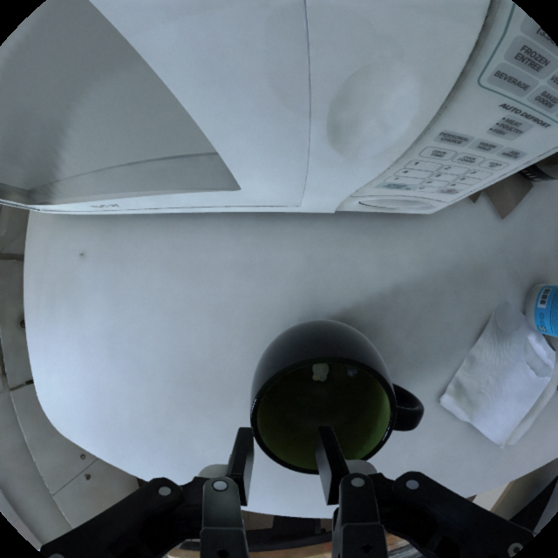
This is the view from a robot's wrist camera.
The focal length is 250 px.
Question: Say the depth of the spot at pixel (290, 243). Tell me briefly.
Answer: Approximately 9.3 inches.

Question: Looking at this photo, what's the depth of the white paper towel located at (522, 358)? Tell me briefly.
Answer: Roughly 7.5 inches.

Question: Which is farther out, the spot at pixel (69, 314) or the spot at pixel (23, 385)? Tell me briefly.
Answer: It's the spot at pixel (23, 385).

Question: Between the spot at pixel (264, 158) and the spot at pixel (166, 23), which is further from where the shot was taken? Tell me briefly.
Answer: The spot at pixel (264, 158) is deeper.

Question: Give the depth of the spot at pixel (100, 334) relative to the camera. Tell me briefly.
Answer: The spot at pixel (100, 334) sits about 10.4 inches away.

